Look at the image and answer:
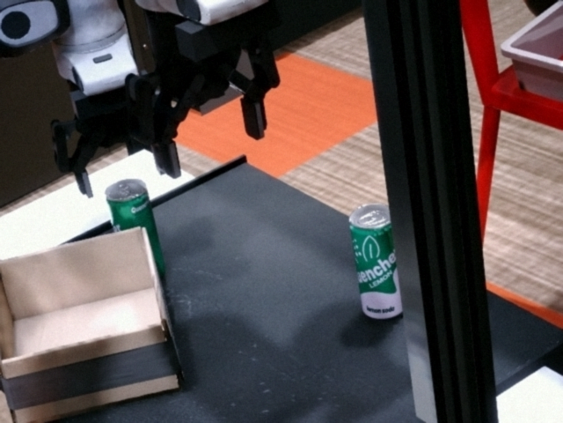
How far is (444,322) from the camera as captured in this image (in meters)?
1.22

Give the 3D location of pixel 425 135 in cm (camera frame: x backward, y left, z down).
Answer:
(-113.1, -10.7, -5.7)

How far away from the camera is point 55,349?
1.65m

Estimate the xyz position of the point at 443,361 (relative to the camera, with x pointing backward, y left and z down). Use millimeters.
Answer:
(-1241, -132, 122)

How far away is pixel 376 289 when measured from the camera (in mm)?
1735

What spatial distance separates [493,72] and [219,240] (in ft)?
3.12

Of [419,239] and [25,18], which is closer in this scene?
[419,239]

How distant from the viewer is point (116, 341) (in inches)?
65.08

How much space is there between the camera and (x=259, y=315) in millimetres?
1814

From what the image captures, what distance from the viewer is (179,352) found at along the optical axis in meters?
1.77

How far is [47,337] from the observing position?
1.82 metres

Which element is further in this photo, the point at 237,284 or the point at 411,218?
the point at 237,284

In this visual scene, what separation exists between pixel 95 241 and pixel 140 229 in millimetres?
56

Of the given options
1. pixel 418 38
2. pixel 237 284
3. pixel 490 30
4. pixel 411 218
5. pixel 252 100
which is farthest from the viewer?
pixel 490 30

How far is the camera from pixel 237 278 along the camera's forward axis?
6.202ft

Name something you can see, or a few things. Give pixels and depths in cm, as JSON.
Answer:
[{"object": "box", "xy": [61, 317], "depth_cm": 185.2}]

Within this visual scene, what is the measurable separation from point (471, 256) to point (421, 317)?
71 millimetres

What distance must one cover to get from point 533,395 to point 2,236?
0.81 metres
